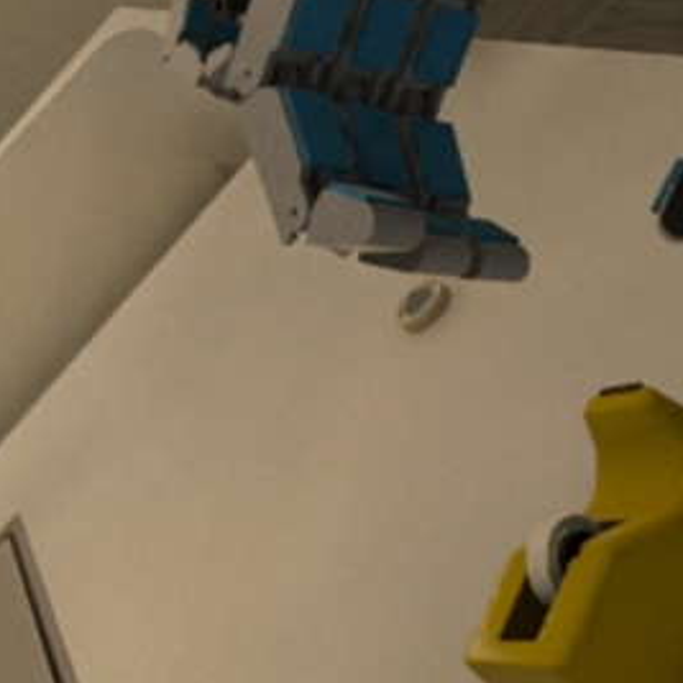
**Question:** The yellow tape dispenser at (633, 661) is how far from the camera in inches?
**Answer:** 21.6

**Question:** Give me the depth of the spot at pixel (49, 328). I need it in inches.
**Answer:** 56.6

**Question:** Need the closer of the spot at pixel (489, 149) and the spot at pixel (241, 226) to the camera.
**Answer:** spot at pixel (489, 149)

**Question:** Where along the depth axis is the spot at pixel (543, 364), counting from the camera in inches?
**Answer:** 31.6

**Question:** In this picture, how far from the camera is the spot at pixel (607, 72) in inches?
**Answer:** 39.1

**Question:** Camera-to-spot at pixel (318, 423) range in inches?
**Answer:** 37.5

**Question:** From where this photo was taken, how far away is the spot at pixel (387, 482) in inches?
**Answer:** 33.0

